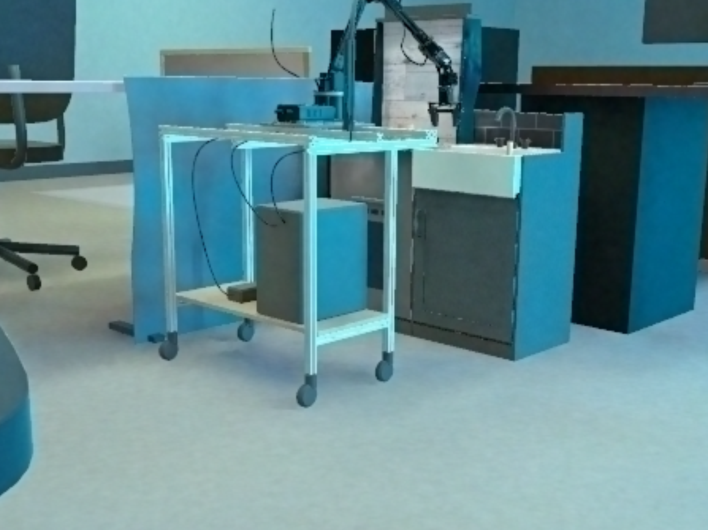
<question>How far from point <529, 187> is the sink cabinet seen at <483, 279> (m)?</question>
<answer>0.3 m</answer>
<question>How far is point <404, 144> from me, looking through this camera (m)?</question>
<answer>2.2 m</answer>
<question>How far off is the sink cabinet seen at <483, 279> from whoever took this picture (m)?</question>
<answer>2.5 m</answer>
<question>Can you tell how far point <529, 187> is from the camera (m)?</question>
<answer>2.4 m</answer>
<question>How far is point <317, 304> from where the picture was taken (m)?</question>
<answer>2.2 m</answer>
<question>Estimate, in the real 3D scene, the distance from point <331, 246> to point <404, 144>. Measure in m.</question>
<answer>0.3 m</answer>
